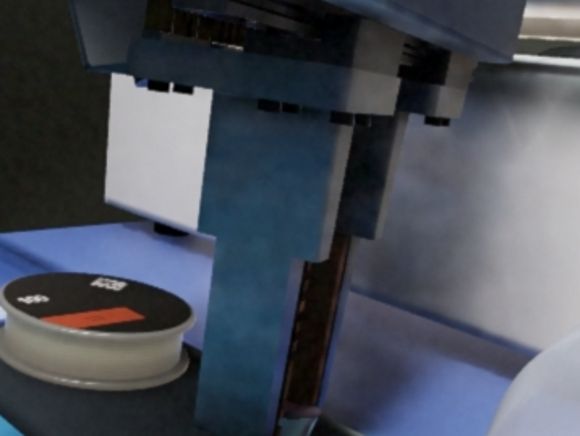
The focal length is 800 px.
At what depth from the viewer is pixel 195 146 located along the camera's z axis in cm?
33.6

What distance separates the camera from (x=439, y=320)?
25.9 centimetres

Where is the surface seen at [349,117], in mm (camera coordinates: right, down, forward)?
(8, -15, 120)

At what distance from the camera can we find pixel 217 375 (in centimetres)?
15.1

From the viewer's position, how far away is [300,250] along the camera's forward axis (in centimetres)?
14.0

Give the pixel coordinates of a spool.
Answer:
(123,329)

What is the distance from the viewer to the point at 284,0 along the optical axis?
101mm

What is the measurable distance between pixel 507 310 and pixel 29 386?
0.14 m

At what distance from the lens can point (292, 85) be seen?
0.382 feet

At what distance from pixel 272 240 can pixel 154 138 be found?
0.22 meters

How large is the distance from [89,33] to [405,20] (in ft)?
0.23

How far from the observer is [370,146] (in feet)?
0.55

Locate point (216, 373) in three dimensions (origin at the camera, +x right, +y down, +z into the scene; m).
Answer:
(-0.014, 0.030, 0.151)

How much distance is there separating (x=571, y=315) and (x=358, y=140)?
9.9 centimetres

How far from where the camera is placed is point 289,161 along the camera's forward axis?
0.14 m
